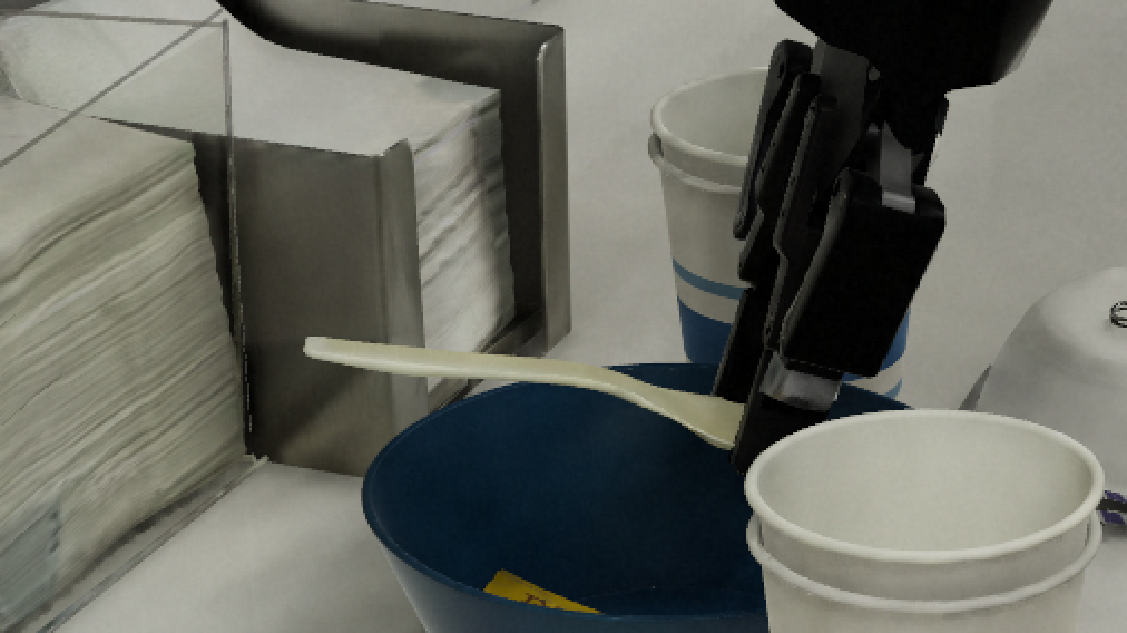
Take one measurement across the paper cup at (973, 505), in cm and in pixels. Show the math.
True size ≈ 8.5 cm
Opposite edges: (751, 505), (1098, 505)
Apparent size = 1098 - 751 = 347 px
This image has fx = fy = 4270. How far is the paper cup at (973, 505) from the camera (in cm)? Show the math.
Distance from the camera = focal length × true size / apparent size = 4270 × 8.5 / 347 = 104.6 cm
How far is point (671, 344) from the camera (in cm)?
147.6
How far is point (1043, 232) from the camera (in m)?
1.565
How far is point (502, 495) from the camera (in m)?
1.272
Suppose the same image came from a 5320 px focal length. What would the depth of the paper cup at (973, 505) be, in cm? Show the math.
Distance from the camera = focal length × true size / apparent size = 5320 × 8.5 / 347 = 130.3 cm
